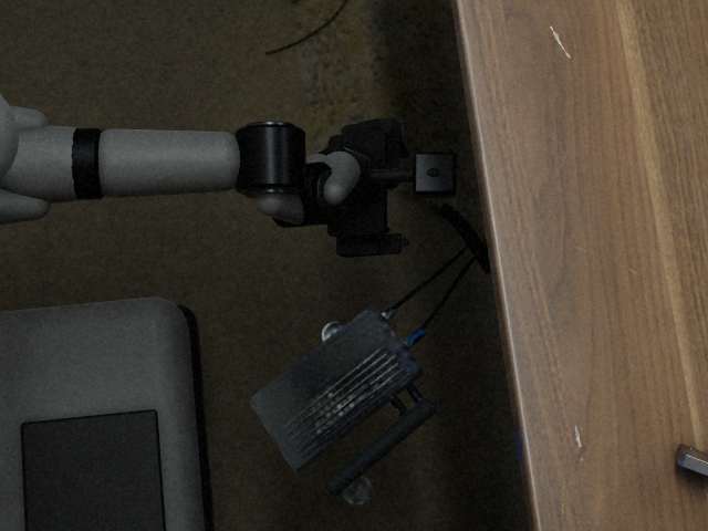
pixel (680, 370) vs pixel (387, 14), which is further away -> Pixel (387, 14)
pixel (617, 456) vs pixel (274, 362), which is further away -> Pixel (274, 362)
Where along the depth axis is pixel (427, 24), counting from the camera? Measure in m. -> Roughly 1.91 m
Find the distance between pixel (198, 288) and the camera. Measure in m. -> Roughly 1.81 m
